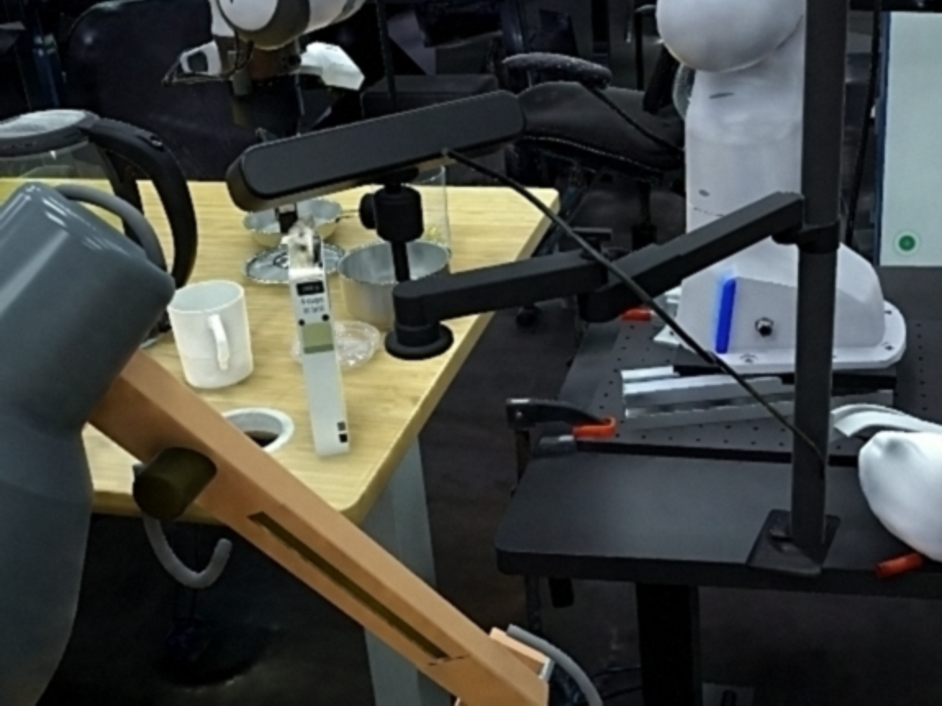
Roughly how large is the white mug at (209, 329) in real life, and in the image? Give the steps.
Actual size ~ 10.7 cm
Endpoints: (202, 282), (218, 387)
Size in the image = sqrt((218 - 202)**2 + (387 - 282)**2) = 106 px
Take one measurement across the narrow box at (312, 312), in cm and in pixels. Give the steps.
Actual size ~ 20.2 cm
Endpoints: (297, 221), (337, 453)
Size in the image = sqrt((337 - 297)**2 + (453 - 221)**2) = 235 px
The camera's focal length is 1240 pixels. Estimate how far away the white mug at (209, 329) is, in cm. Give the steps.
Distance from the camera = focal length * actual size / size in the image = 1240 * 10.7 / 106 = 125.2 cm
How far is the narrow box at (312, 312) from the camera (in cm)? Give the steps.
Distance from the camera = focal length * actual size / size in the image = 1240 * 20.2 / 235 = 106.6 cm
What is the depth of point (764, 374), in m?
1.15
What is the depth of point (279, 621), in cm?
203.1
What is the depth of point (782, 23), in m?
1.01
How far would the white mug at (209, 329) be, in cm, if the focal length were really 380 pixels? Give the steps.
Distance from the camera = focal length * actual size / size in the image = 380 * 10.7 / 106 = 38.4 cm
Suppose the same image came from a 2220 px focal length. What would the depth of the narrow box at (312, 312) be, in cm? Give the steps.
Distance from the camera = focal length * actual size / size in the image = 2220 * 20.2 / 235 = 190.8 cm
